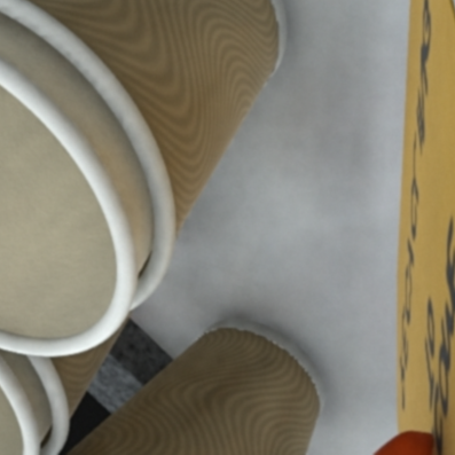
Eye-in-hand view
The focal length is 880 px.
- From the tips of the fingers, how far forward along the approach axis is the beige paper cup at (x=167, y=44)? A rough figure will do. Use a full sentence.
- Measured along the approach axis, the fingertips are short of the beige paper cup at (x=167, y=44) by 7 centimetres.
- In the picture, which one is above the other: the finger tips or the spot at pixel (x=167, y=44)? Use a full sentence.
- In the picture, the spot at pixel (x=167, y=44) is above the finger tips.
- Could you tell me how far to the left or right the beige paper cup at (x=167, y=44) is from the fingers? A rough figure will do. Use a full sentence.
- The arm's lateral step to align the jaws with the beige paper cup at (x=167, y=44) is 4 centimetres left.
